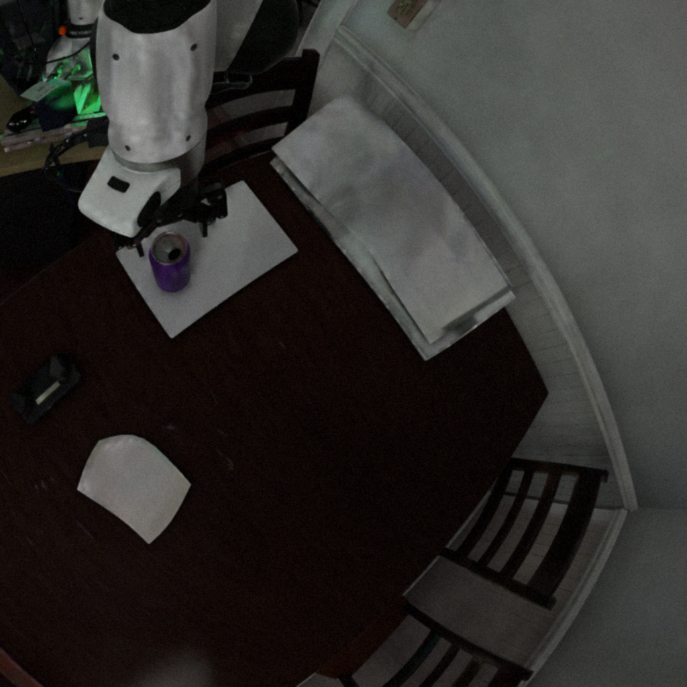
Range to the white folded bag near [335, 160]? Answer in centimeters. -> 63.4 centimetres
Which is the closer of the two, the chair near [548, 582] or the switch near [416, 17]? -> The switch
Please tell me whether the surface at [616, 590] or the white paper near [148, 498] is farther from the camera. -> The surface at [616, 590]
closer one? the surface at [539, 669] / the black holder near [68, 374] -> The black holder near [68, 374]
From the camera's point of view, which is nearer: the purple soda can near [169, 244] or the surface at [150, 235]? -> The purple soda can near [169, 244]
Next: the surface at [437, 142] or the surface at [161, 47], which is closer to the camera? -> The surface at [161, 47]
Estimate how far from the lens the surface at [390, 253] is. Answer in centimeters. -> 67.4 centimetres
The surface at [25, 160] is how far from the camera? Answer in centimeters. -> 42.3 centimetres
